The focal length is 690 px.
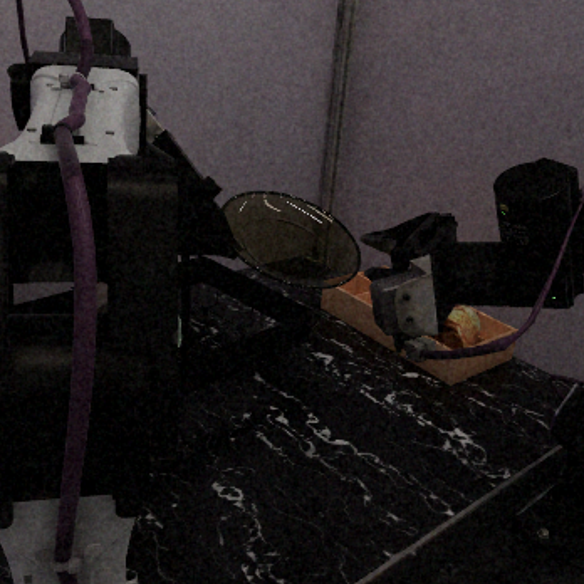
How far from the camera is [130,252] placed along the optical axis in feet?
0.860

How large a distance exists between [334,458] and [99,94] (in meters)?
0.612

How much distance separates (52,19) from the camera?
1003 millimetres

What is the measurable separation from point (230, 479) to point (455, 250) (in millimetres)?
402

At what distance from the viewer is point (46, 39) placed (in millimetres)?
1008

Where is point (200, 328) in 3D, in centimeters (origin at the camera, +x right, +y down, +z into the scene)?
(-15.3, 6.0, 115.9)

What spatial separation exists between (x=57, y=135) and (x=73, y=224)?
6.7cm

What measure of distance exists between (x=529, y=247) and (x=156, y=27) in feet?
2.655

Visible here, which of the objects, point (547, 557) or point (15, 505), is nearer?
point (15, 505)

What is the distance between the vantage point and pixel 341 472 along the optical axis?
851 mm

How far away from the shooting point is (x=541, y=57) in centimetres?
108.2

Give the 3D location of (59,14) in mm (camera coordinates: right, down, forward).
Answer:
(-341, -408, 1007)

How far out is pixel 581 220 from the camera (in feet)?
1.827

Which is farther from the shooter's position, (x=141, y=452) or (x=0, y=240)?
(x=141, y=452)

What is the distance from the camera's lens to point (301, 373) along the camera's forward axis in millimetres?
1054

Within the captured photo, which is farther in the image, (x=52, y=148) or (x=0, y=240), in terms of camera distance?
(x=52, y=148)

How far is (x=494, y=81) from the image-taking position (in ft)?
3.784

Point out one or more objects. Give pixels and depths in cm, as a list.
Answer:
- dark glass plate (265, 222): 74.2 cm
- black dish rack (277, 336): 99.8 cm
